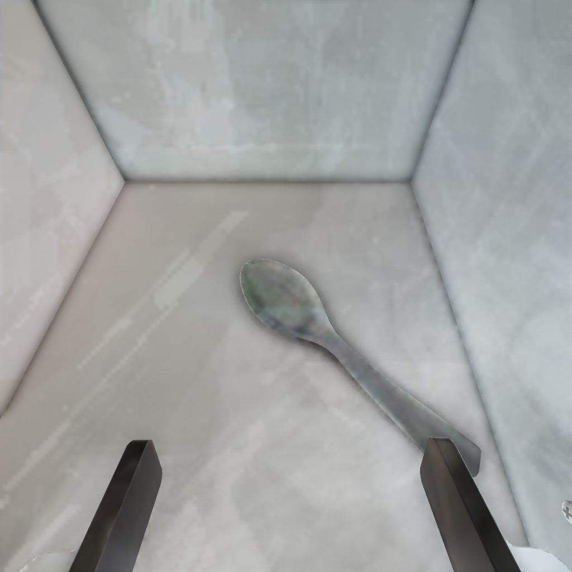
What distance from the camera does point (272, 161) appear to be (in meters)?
0.248

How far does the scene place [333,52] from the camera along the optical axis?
18.8 cm

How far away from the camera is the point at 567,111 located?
109 mm

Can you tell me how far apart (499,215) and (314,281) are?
10.2 cm

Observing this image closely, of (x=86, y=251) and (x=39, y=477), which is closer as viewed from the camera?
(x=39, y=477)

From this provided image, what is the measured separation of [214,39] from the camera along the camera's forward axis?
0.606 ft

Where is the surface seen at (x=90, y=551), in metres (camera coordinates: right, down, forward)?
(-0.044, 0.060, 0.071)

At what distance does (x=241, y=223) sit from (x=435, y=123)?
150mm

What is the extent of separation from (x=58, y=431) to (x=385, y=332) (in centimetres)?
17.3

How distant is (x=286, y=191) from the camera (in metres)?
0.254

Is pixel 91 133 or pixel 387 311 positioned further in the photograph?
pixel 91 133

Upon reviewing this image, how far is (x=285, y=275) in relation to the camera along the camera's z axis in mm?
198

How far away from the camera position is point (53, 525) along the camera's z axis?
13.0cm

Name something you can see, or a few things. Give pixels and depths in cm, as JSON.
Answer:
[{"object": "grey utensil", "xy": [298, 298], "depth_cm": 19.0}]

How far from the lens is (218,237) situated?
225mm

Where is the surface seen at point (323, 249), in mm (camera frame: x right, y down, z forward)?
(26, -25, 216)

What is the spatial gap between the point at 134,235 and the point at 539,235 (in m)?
0.233

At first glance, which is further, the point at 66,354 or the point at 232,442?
the point at 66,354
